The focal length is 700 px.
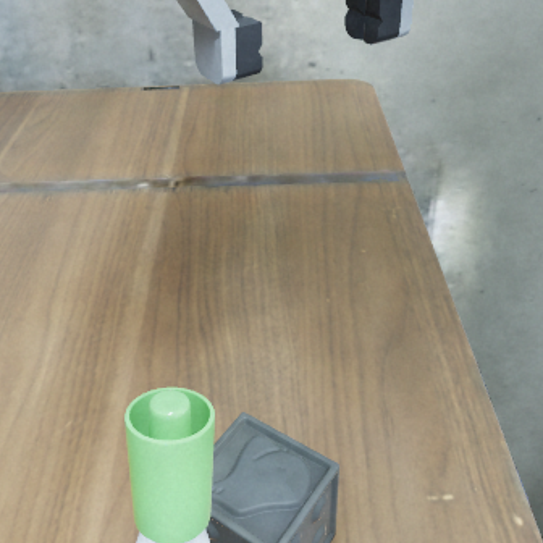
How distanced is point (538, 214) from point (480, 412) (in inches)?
22.71

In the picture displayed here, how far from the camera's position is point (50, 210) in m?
0.592

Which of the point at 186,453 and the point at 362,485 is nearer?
the point at 186,453

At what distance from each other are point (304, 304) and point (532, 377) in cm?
71.8

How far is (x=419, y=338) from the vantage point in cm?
47.0

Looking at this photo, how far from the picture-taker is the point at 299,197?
0.605 meters

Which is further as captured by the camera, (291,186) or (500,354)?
(500,354)

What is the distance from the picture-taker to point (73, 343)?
1.526 feet

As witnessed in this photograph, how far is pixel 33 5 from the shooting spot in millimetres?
746

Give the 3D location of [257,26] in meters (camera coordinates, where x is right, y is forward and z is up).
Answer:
(-0.004, 0.200, 0.072)

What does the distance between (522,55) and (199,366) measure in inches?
22.58

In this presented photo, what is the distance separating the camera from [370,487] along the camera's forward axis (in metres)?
0.385

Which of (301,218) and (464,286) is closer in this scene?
(301,218)

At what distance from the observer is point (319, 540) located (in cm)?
34.0

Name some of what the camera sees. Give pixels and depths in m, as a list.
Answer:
- green marker cap (173,424): 0.133 m

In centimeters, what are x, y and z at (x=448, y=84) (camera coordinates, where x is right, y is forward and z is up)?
(20.7, 82.1, 22.0)

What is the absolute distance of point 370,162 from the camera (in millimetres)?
652
